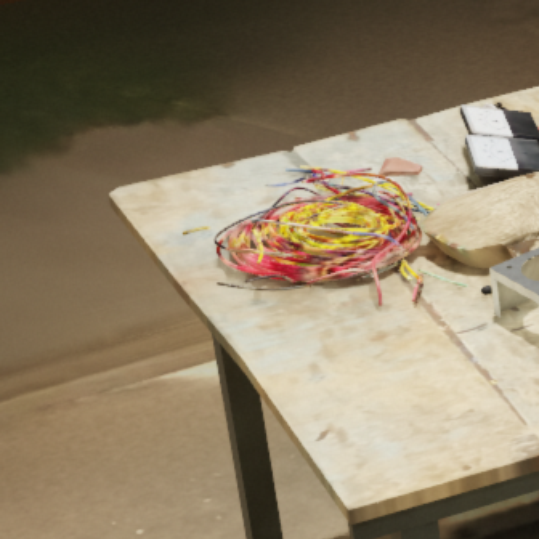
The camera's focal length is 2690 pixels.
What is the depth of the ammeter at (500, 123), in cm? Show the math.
Physical size: about 9.6 cm
Opposite edges: (462, 116), (538, 130)
Size in pixels = sqrt((538 - 462)^2 + (130 - 116)^2) = 77 px
Depth = focal length * physical size / size in pixels = 2690 * 9.6 / 77 = 335.4 cm
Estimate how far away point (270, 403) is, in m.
2.856
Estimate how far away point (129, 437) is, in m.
4.266
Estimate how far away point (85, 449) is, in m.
4.243
